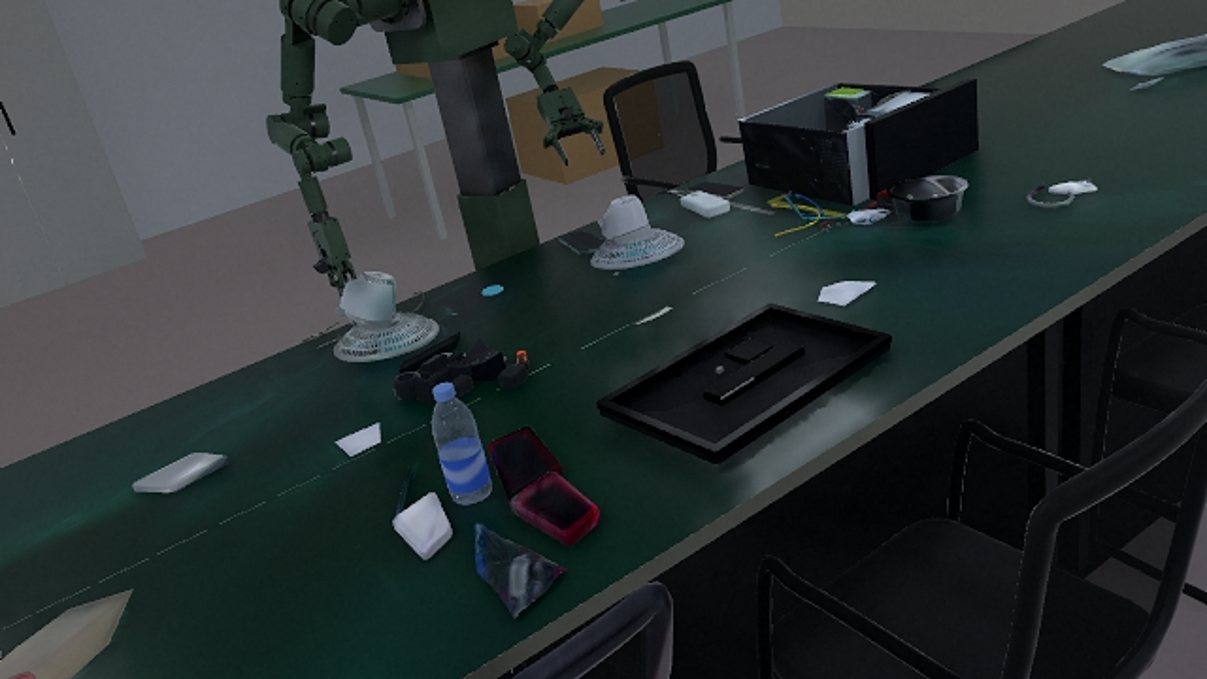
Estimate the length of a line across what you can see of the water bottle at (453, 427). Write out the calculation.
Real size ~ 20.2 cm
Edges: (441, 383), (475, 503)
Apparent size = sqrt((475 - 441)**2 + (503 - 383)**2) = 125 px
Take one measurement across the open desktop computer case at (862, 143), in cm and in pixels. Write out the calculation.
Real size ~ 59.9 cm
Edges: (743, 147), (978, 140)
Apparent size = sqrt((978 - 743)**2 + (147 - 140)**2) = 235 px
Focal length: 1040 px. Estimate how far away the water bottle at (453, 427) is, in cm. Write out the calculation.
Distance from the camera = focal length * real size / apparent size = 1040 * 20.2 / 125 = 168.1 cm
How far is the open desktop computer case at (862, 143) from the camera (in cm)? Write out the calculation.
Distance from the camera = focal length * real size / apparent size = 1040 * 59.9 / 235 = 265.1 cm
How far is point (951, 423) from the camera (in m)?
2.932
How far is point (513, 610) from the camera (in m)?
1.364
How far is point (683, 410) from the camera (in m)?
1.750
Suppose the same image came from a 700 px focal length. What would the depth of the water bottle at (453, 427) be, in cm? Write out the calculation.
Distance from the camera = focal length * real size / apparent size = 700 * 20.2 / 125 = 113.1 cm
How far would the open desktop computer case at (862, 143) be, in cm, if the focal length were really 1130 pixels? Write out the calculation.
Distance from the camera = focal length * real size / apparent size = 1130 * 59.9 / 235 = 288.0 cm
